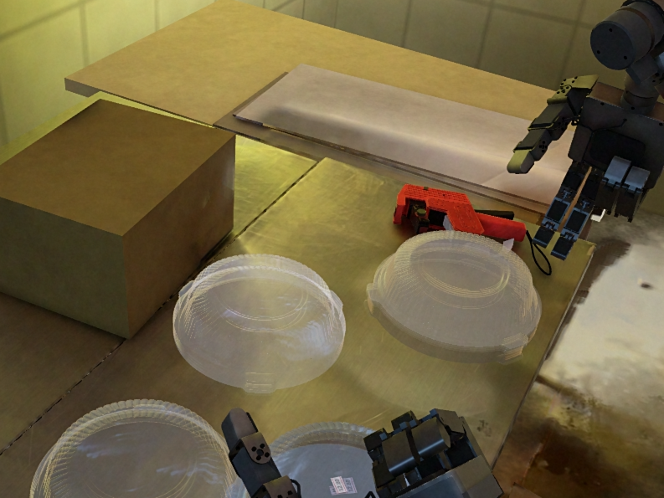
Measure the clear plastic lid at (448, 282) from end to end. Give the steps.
Real size ≈ 22.5 cm
Edge pixels: (391, 254), (535, 326)
Size in pixels = √((535 - 391)² + (326 - 254)²) = 161 px
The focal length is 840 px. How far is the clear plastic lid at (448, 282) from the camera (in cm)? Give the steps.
Depth = focal length × real size / size in pixels = 840 × 22.5 / 161 = 117.4 cm
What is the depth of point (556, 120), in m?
1.12
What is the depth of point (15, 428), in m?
1.04
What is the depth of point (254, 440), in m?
0.69
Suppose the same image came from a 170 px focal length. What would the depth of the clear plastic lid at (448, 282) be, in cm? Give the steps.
Depth = focal length × real size / size in pixels = 170 × 22.5 / 161 = 23.8 cm
